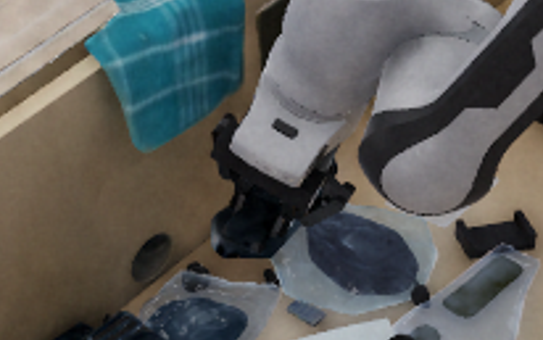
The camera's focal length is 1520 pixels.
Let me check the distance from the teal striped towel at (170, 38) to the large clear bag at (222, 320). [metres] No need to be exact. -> 0.3 meters
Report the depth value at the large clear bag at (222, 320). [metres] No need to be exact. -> 1.4 meters
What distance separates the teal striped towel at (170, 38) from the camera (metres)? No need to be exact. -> 1.2 meters
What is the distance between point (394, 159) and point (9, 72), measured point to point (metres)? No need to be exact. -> 0.3 meters
